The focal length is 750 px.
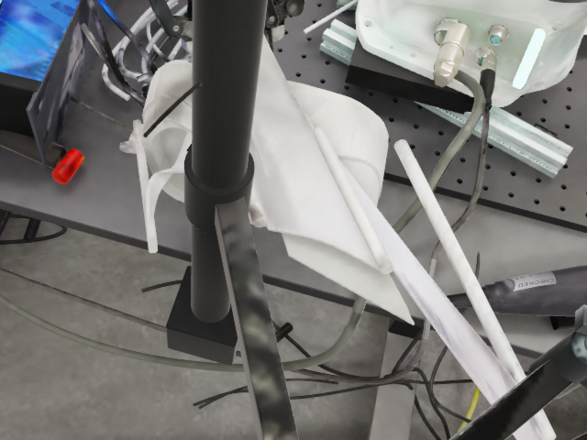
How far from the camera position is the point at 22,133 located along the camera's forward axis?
2.170 feet

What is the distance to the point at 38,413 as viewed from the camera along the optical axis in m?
1.295

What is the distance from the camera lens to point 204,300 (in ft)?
1.904

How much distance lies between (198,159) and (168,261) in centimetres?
107.1

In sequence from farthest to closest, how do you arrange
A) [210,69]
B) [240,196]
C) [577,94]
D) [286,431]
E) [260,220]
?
1. [577,94]
2. [260,220]
3. [240,196]
4. [286,431]
5. [210,69]

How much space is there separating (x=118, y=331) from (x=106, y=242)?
18.9cm

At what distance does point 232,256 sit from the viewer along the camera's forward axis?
0.425m

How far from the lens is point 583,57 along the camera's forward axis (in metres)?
0.817

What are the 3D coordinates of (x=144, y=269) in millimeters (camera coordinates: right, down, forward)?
(-291, 97, 1450)

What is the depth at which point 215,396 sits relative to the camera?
1341mm

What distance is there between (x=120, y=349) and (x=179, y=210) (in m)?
0.298

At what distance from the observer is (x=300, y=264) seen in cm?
66.4

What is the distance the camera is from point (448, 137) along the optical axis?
0.739 metres

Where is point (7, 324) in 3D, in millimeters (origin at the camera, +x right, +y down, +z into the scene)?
(-525, 193, 1364)

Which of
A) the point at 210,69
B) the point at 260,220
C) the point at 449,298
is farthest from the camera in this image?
the point at 449,298

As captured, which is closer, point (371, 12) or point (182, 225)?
point (182, 225)

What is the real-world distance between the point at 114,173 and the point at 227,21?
15.57 inches

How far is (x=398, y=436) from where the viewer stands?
4.151ft

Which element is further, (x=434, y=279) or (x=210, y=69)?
(x=434, y=279)

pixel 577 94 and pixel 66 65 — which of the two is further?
pixel 577 94

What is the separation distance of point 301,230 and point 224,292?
0.118 metres

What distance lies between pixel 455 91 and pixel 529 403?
0.395 meters

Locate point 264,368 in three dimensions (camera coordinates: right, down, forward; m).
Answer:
(-0.015, 0.079, 0.395)
